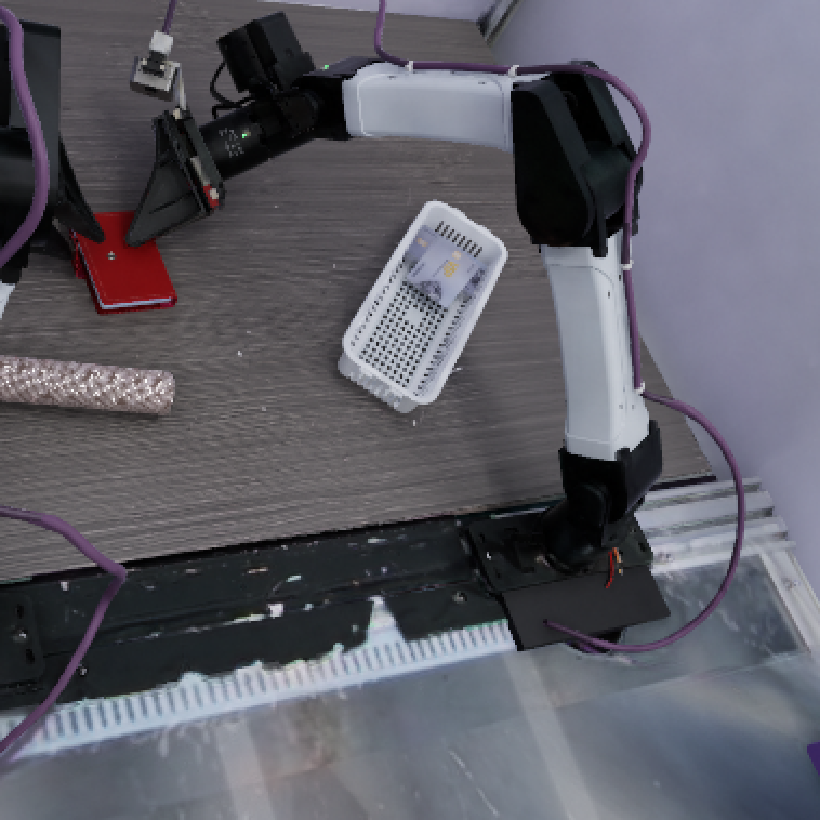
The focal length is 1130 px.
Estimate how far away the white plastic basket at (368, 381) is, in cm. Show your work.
Real size ≈ 11.0 cm
Opposite edges: (376, 279), (469, 334)
Size in the image = √((469 - 376)² + (334 - 279)²) = 108 px
Depth = focal length · real size / size in the image = 1130 · 11.0 / 108 = 115.1 cm
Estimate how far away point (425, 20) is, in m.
1.506
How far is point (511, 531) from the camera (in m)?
1.070
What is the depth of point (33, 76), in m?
0.613
